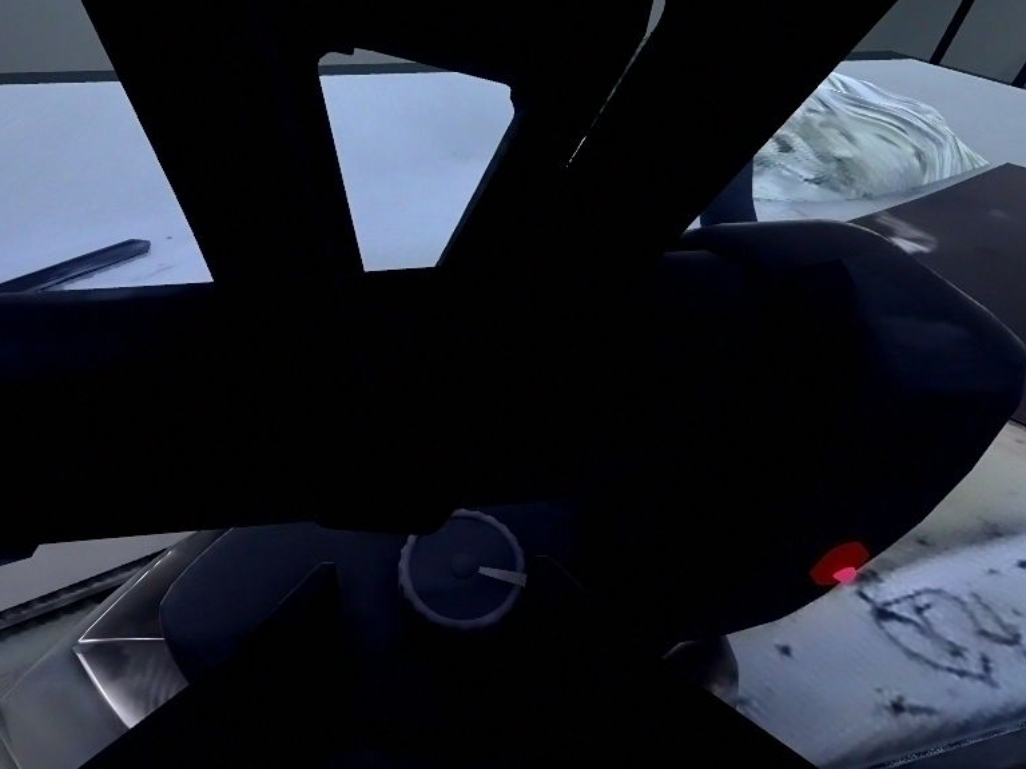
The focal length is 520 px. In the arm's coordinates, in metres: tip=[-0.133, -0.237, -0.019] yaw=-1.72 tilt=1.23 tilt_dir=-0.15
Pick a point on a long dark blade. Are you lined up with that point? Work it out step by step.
Long dark blade: at (31, 282)
Where the gripper would land if lowered straight down: (436, 600)
Gap right in the image ≈ -0.221 m
Gap up in the image ≈ 0.207 m
Image right, in the arm's axes = (cos(yaw), sin(yaw)) = (cos(-1.72), sin(-1.72)) = (-0.149, -0.989)
Image up, in the arm's axes = (-sin(yaw), cos(yaw)) = (0.989, -0.149)
Move = gap right × image right + gap up × image up = -0.221 × (-0.149, -0.989) + 0.207 × (0.989, -0.149) = (0.238, 0.188) m
Goal = tip + move = (-0.133, -0.237) + (0.238, 0.188) = (0.105, -0.049) m
Length of the move = √(0.238² + 0.188²) = 0.303 m
Lined up (within 0.02 m)? 0.303 ≥ 0.02, so no
